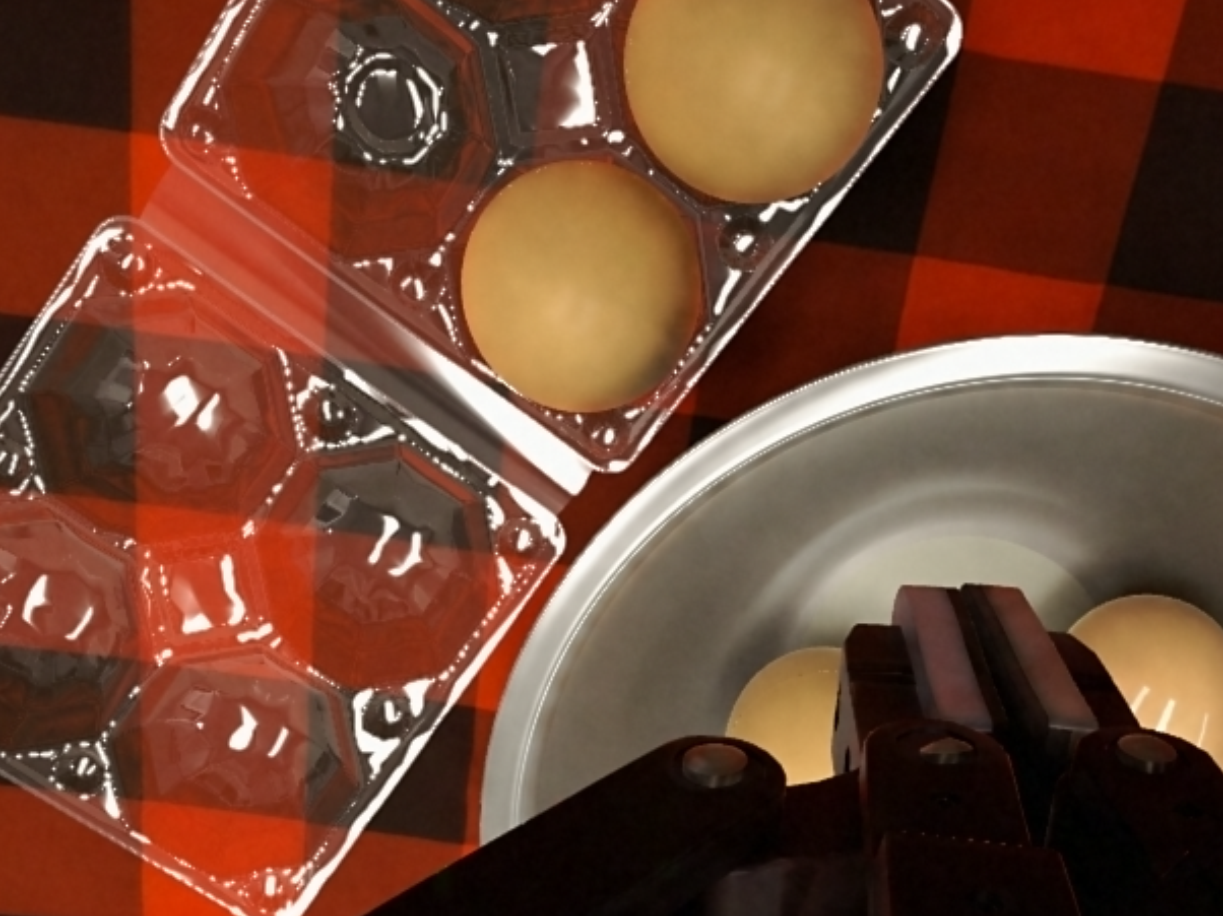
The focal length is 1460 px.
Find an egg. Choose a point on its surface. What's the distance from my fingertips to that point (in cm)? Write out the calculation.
Where the fingertips would meet: at (941, 661), depth ≈ 17.0 cm
Egg: at (764, 96), depth ≈ 22.6 cm
Ahead = object depth - fingertip depth = 22.6 - 17.0 = 5.6 cm
Right of the fingertips ≈ -1.7 cm
Down from the fingertips ≈ -8.8 cm
Straight-line distance = sqrt(ahead^2 + right^2 + down^2) = sqrt(5.6^2 + (-1.7)^2 + (-8.8)^2) = 10.6 cm
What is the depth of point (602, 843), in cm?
10.6
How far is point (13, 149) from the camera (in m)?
0.296
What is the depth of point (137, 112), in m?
0.292
